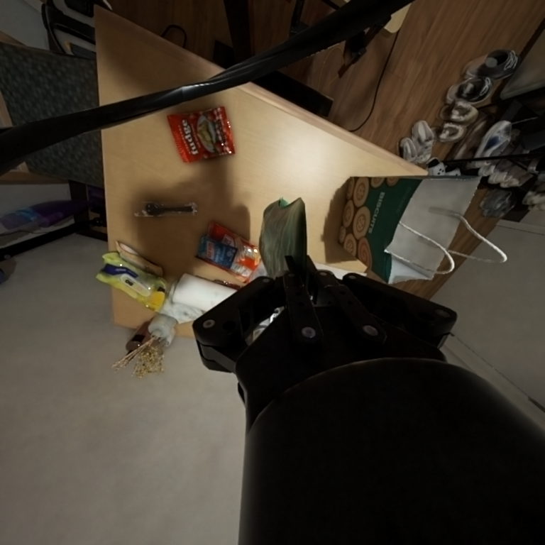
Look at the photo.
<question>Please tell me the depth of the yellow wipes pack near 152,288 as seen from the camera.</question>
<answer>Depth: 61.7 centimetres.</answer>
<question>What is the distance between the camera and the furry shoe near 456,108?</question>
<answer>Approximately 109.2 centimetres.</answer>
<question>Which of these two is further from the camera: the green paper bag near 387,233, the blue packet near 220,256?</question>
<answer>The blue packet.</answer>
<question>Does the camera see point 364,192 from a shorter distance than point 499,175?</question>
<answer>Yes.</answer>
